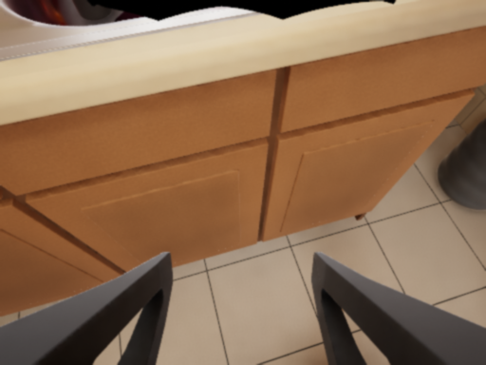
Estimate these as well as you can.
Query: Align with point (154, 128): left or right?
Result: Left
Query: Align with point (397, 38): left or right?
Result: Right
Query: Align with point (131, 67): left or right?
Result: Left
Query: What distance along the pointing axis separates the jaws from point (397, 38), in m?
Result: Around 0.304 m
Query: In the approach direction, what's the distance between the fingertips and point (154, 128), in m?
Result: Around 0.312 m
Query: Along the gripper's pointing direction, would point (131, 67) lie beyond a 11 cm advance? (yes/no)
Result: Yes
